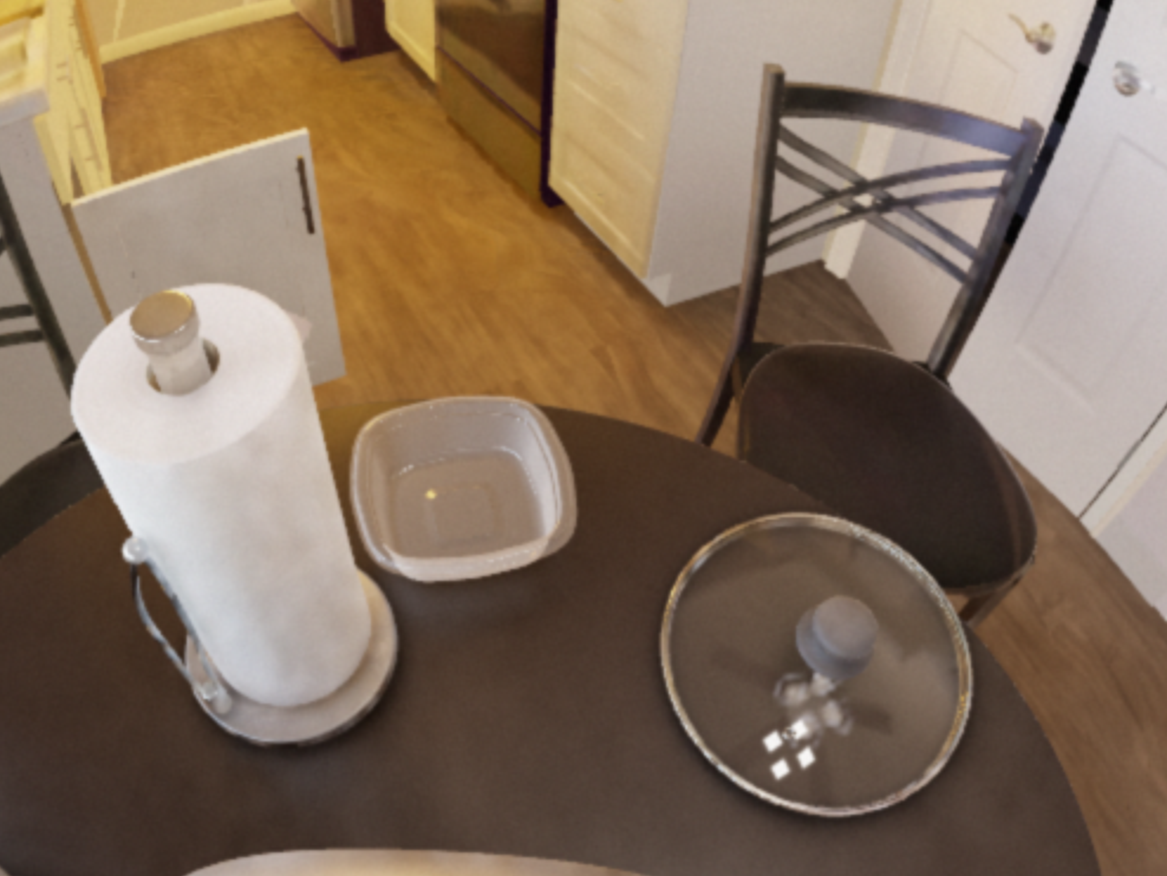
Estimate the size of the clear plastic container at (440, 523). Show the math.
Actual size ≈ 18.0 cm
Edges: (352, 509), (571, 465)
Size in the image = √((571 − 352)² + (509 − 465)²) = 223 px
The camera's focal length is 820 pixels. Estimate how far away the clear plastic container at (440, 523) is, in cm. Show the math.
Distance = focal length × actual size / size in the image = 820 × 18.0 / 223 = 66.2 cm
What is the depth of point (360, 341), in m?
1.911
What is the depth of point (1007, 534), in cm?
101.5
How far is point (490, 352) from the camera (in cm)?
189.1
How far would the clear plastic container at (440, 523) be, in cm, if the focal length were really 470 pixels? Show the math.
Distance = focal length × actual size / size in the image = 470 × 18.0 / 223 = 37.9 cm
